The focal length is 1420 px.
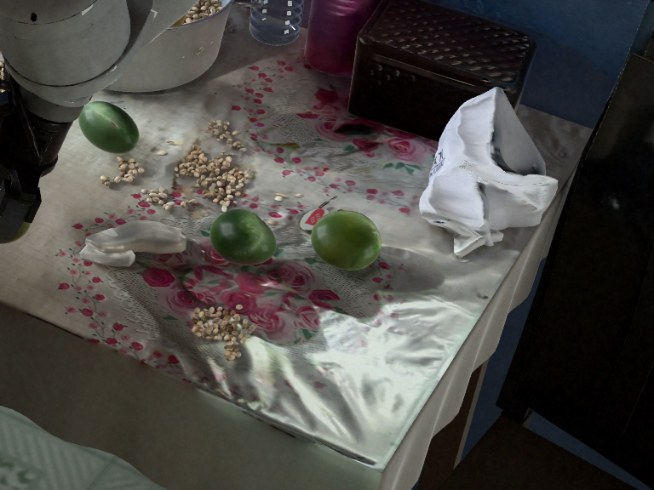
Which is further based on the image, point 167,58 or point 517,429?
point 517,429

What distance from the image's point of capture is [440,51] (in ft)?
6.058

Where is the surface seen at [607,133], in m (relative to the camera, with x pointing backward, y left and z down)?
(-1.771, -0.350, -0.140)

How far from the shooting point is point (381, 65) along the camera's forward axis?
6.065ft

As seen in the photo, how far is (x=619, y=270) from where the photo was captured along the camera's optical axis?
184.5 cm

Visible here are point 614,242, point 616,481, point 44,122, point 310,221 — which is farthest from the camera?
point 616,481

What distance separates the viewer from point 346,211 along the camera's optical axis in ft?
5.418

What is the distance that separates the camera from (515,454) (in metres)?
1.973

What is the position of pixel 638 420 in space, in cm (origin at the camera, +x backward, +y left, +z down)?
(-193.1, -42.3, 23.9)

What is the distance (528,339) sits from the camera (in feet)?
6.512

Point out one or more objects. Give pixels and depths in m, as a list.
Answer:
- dark brown basket (423, 118): 1.875 m
- white wrapped packet (110, 253): 1.604 m
- white cloth (482, 139): 1.755 m

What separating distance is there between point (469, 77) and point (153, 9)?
2.239ft

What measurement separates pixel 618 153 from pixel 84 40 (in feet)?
2.782

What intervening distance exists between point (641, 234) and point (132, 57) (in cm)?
83.9

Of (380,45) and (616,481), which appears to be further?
(616,481)

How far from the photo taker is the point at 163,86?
6.157 ft

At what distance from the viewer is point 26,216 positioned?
1479mm

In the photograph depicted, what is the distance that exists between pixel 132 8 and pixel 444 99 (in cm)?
70.5
